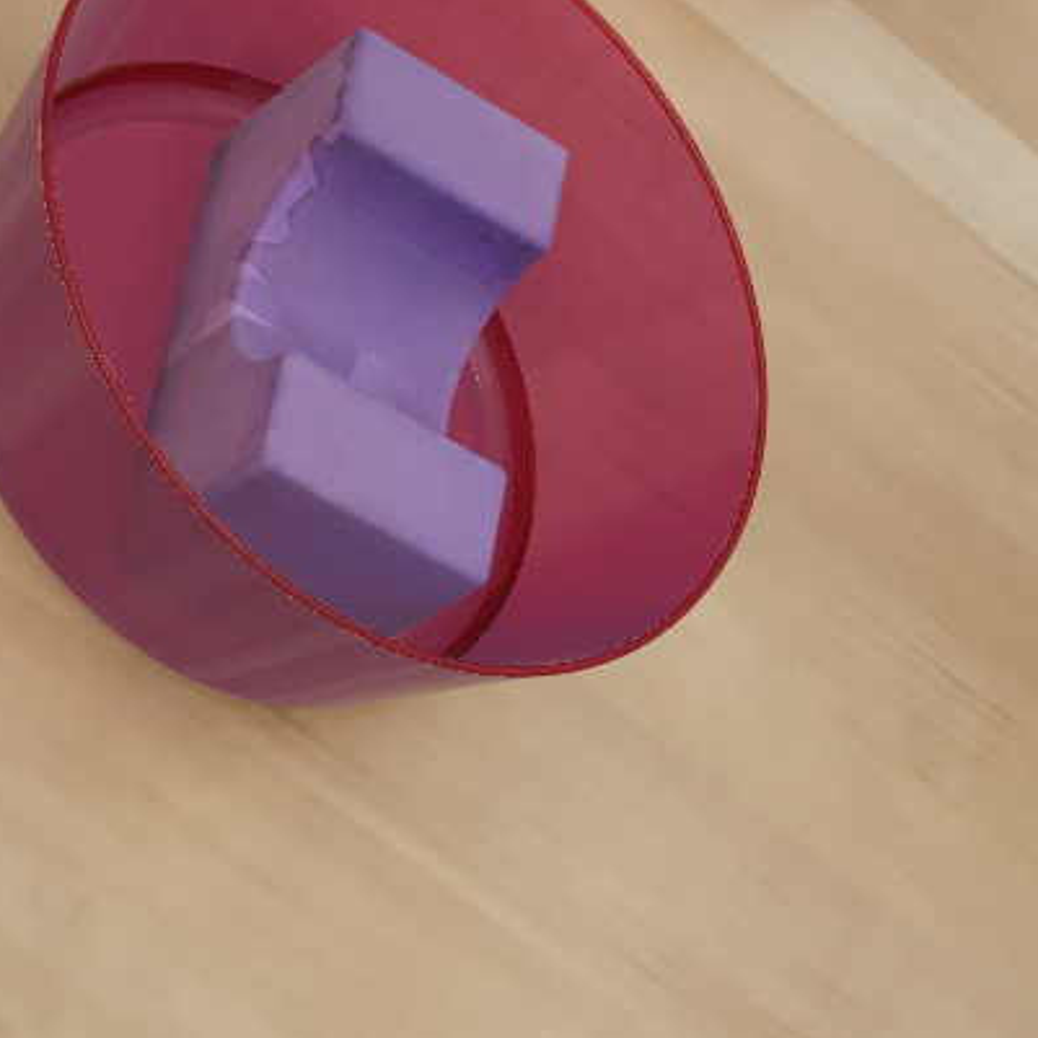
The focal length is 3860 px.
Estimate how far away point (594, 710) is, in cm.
56.9
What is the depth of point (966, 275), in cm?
65.3
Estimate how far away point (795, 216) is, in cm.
63.4
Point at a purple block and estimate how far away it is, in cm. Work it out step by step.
Position in the image: (348, 174)
Endpoints: (181, 283), (468, 355)
Apparent size = √((468 − 181)² + (355 − 283)²) = 296 px
Real size ≈ 4.2 cm
Depth = focal length × real size ÷ apparent size = 3860 × 4.2 ÷ 296 = 54.8 cm
